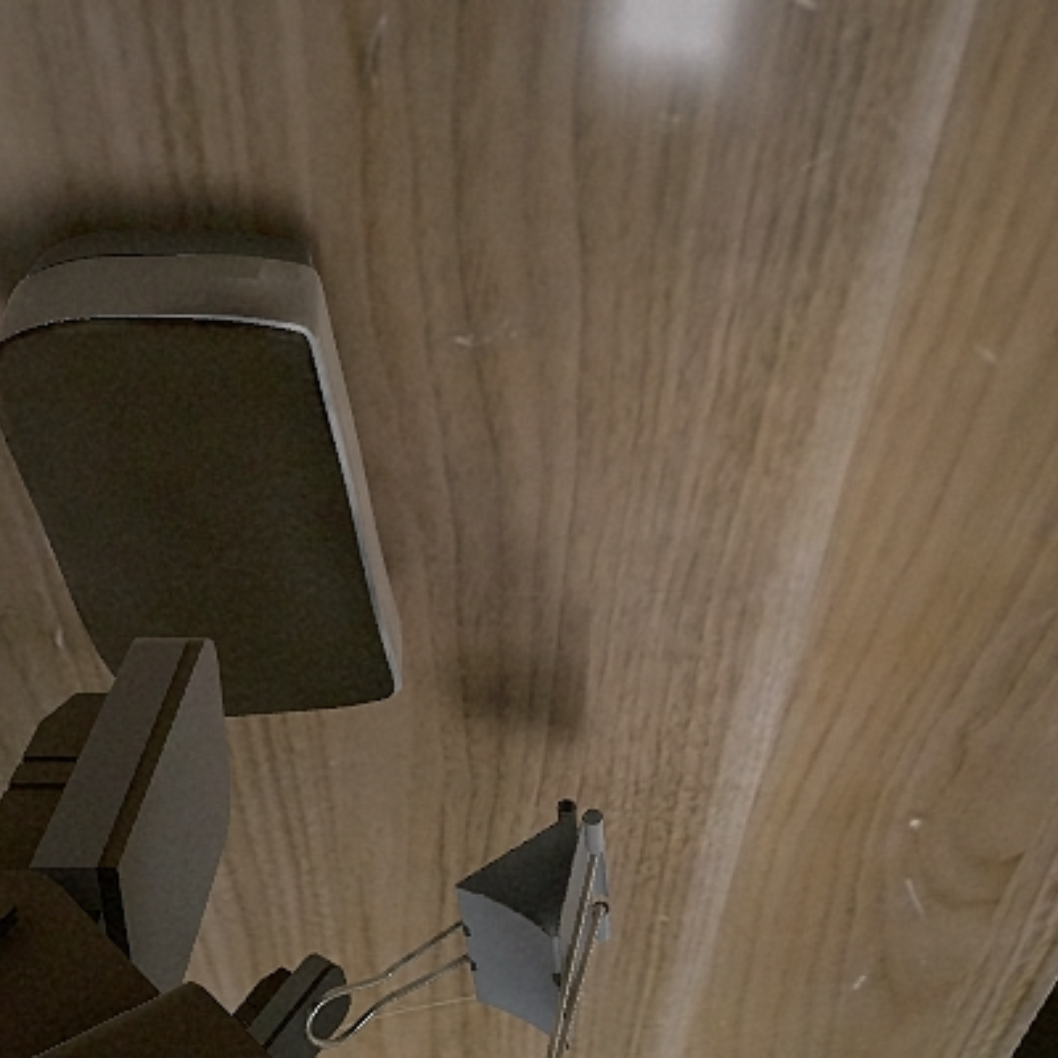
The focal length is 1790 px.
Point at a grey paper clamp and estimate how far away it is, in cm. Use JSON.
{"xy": [540, 919], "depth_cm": 41.0}
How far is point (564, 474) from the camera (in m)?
0.367
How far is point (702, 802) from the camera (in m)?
0.464
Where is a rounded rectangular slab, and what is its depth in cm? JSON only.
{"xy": [183, 406], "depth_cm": 31.1}
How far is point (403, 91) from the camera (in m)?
0.295
